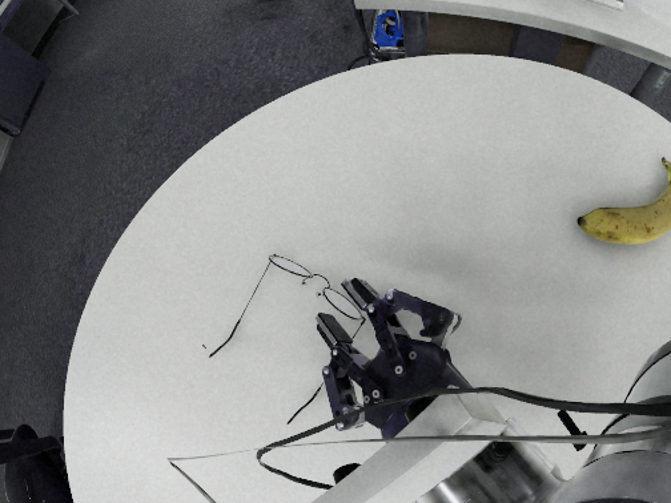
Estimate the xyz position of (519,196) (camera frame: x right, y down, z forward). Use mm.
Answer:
(203, -58, 350)

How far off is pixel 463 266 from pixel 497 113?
0.627 ft

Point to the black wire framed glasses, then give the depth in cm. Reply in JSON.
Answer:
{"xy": [342, 305], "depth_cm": 33.8}

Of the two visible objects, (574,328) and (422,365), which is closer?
(422,365)

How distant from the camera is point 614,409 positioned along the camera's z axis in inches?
3.97

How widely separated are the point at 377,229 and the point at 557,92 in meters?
0.300

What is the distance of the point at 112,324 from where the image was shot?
1.400 feet

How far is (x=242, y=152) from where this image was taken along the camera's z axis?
1.425ft

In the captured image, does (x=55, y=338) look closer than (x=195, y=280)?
No

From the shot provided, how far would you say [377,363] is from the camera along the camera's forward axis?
0.264 meters

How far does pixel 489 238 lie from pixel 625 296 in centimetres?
18.0

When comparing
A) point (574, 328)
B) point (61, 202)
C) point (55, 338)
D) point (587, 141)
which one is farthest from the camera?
point (61, 202)

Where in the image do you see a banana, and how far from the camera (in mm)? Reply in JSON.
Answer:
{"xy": [603, 221], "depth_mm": 293}

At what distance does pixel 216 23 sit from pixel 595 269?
6.436ft

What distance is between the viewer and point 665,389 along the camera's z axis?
0.383 feet

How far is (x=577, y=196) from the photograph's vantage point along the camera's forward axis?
1.098ft

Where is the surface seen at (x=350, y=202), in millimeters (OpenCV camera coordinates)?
(17, -54, 389)

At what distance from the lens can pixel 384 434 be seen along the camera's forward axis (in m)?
0.220

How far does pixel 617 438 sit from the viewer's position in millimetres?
95
